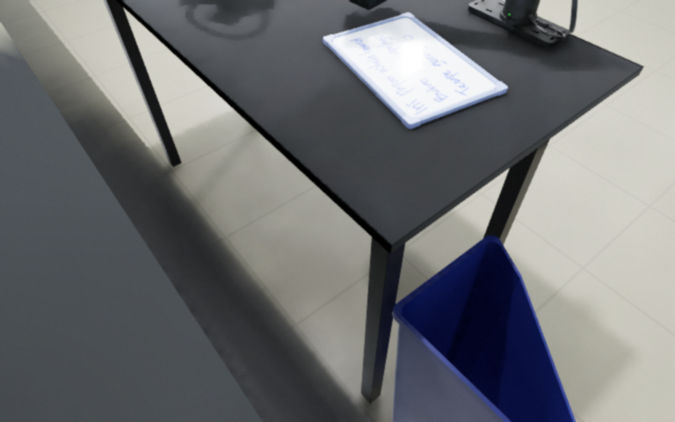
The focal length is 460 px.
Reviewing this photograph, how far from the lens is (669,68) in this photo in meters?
2.12

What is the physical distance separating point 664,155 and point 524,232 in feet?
2.36

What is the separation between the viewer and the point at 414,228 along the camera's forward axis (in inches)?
23.43

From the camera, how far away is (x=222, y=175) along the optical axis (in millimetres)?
1704

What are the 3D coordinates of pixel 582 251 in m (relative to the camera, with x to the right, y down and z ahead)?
(0.777, 0.127, 1.468)

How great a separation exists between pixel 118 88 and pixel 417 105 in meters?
1.76

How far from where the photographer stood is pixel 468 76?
0.80 metres

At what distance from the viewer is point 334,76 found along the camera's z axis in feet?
2.68

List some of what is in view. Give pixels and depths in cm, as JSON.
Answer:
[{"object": "small white whiteboard", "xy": [431, 90], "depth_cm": 77.1}]

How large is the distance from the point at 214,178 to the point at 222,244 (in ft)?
1.01

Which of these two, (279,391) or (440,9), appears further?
(279,391)

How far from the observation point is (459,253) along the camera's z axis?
57.73 inches

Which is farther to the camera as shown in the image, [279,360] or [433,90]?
[279,360]

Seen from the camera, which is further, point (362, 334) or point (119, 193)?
point (119, 193)

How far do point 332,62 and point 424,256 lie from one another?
79.6cm

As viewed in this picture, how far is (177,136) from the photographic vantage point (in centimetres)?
184.8

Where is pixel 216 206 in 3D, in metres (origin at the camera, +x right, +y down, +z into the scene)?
(-0.420, -0.017, 1.607)

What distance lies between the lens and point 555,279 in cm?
140.2
